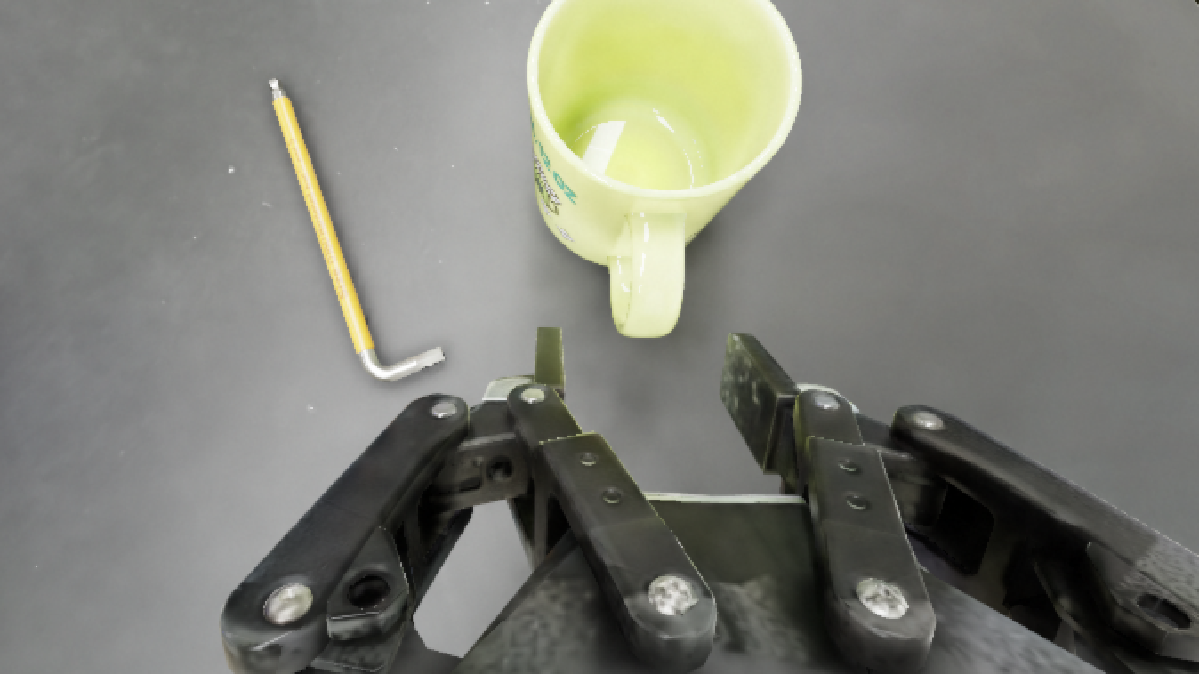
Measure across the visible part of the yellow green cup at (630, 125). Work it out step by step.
Actual span ≈ 7.6 cm
Edges: (526, 64), (739, 189)
Apparent span = √((739 − 526)² + (189 − 64)²) = 247 px
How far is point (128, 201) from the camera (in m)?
0.27
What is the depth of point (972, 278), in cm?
26.2
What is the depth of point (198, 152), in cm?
27.6
